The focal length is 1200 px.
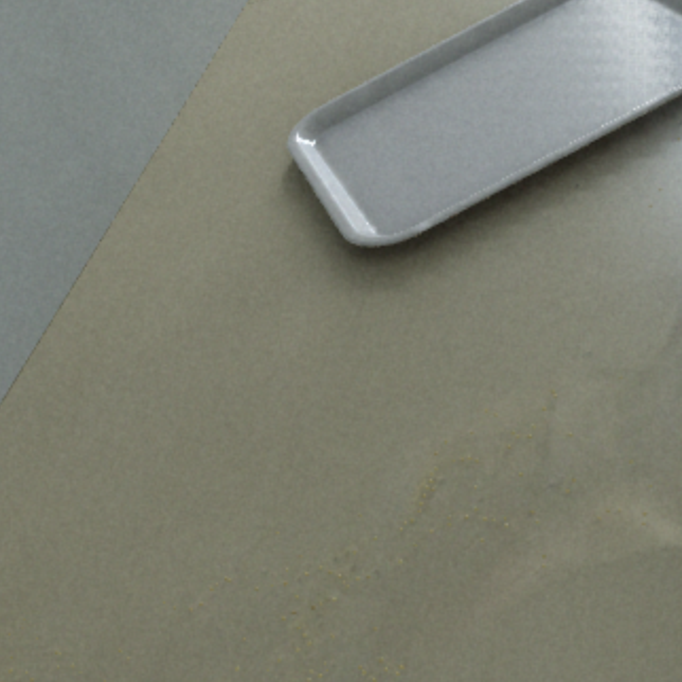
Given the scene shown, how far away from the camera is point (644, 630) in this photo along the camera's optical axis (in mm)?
411

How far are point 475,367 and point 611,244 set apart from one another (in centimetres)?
9.6

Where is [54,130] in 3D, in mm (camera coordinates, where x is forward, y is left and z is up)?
(784, 184, 135)

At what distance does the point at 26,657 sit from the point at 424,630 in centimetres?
19.1

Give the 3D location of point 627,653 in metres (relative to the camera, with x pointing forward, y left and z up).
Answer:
(0.407, -0.100, -0.108)

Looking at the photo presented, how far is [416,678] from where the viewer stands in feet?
1.425

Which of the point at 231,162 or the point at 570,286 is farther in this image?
the point at 231,162

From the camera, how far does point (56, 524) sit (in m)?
0.593

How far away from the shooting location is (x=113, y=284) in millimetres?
757

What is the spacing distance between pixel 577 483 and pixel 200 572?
171 mm

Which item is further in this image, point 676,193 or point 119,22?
point 119,22

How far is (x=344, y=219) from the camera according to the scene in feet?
2.233

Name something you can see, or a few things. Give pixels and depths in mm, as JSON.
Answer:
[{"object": "white tray", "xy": [441, 138], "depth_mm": 725}]

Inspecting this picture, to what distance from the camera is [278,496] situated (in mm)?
542

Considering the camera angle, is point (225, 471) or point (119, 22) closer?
point (225, 471)

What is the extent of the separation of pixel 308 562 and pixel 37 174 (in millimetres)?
371

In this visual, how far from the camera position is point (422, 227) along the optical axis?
0.642m

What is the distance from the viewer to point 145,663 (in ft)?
1.627
